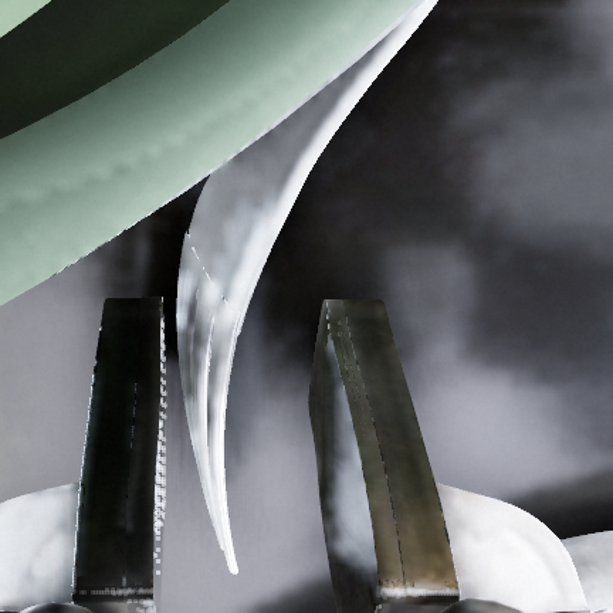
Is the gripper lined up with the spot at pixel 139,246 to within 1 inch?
yes

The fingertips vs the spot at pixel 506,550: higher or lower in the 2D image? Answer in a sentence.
The fingertips are higher in the 2D image.

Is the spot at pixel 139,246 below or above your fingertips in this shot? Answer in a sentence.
In the shot, the spot at pixel 139,246 is above the fingertips.

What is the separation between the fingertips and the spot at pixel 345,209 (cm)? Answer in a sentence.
The spot at pixel 345,209 lies roughly 2.2 centimeters from the fingertips.

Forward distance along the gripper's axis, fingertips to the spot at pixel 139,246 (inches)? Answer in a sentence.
Measured along the approach axis, the fingertips are short of the spot at pixel 139,246 by 0.5 inches.

